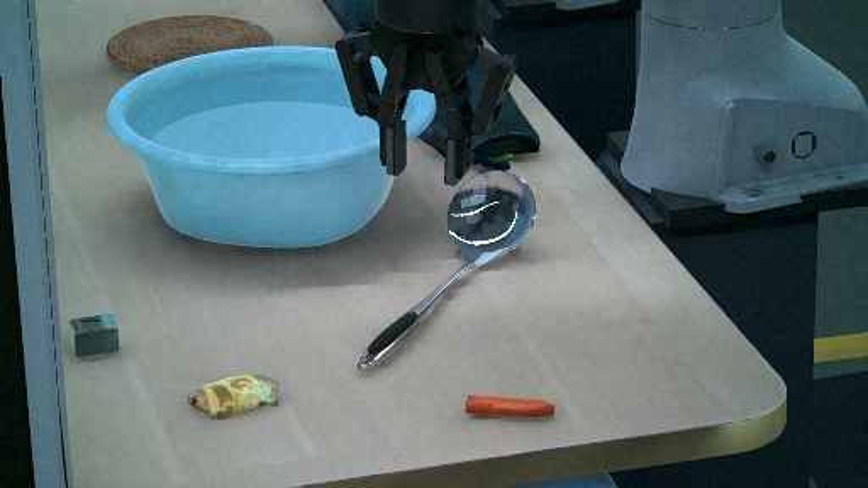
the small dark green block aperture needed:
4 centimeters
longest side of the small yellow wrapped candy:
7 centimeters
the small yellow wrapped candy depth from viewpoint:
211 centimeters
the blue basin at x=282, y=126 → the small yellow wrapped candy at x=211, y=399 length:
41 centimeters
